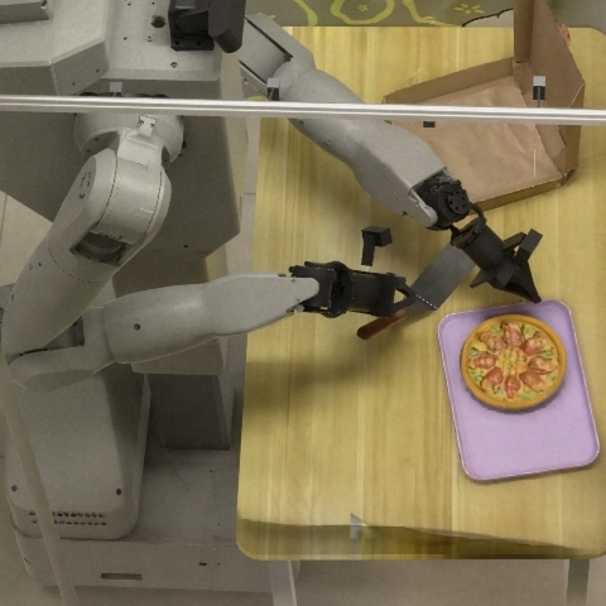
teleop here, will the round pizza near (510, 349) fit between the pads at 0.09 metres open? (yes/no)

no

